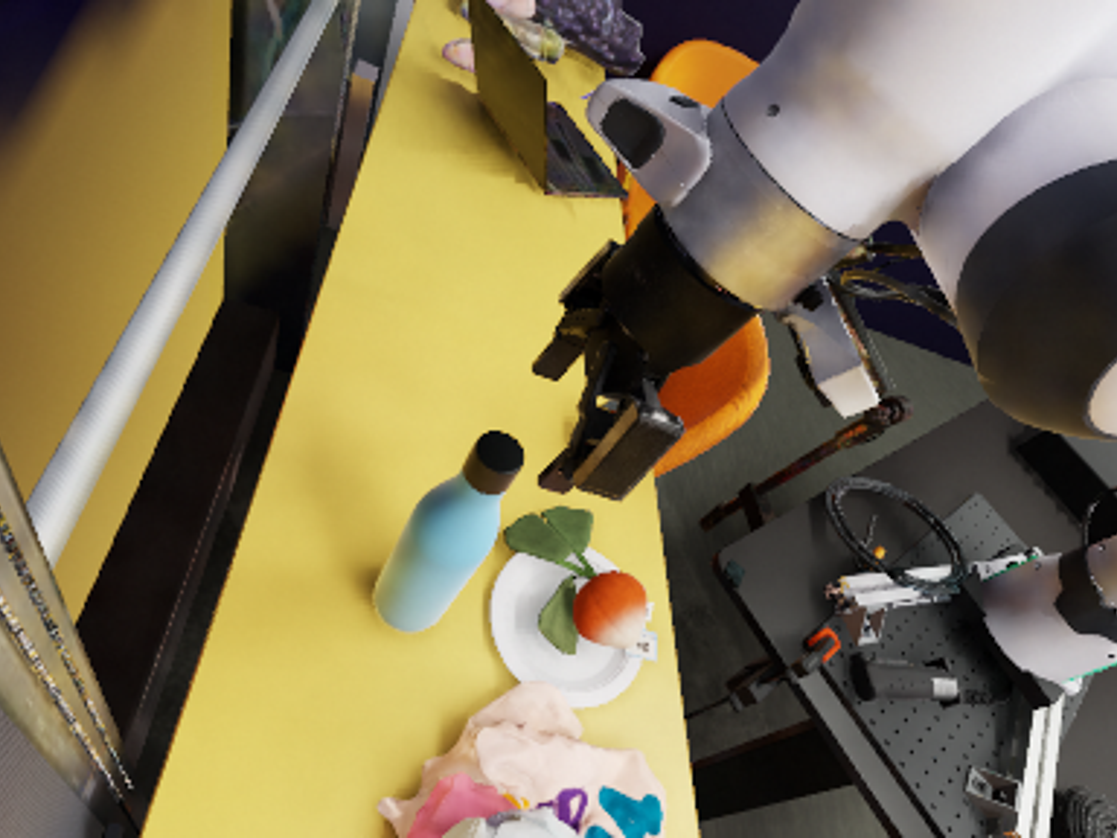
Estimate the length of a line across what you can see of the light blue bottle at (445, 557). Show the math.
Actual size ≈ 6.5 cm
Edges: (400, 535), (474, 572)
Size in pixels = sqrt((474 - 400)^2 + (572 - 535)^2) = 83 px
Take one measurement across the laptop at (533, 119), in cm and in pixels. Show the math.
Actual size ≈ 34.4 cm
Edges: (471, 32), (588, 197)
Size in pixels = sqrt((588 - 471)^2 + (197 - 32)^2) = 202 px
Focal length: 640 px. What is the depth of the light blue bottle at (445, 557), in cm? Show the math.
Depth = focal length * actual size / size in pixels = 640 * 6.5 / 83 = 50.1 cm
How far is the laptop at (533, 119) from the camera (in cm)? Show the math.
Depth = focal length * actual size / size in pixels = 640 * 34.4 / 202 = 109.0 cm
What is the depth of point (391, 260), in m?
0.880
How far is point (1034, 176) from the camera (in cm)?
22.2
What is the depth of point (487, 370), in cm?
83.6
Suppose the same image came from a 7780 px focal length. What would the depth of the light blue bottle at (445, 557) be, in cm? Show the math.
Depth = focal length * actual size / size in pixels = 7780 * 6.5 / 83 = 609.3 cm
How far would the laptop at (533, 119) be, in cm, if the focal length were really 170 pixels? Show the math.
Depth = focal length * actual size / size in pixels = 170 * 34.4 / 202 = 29.0 cm
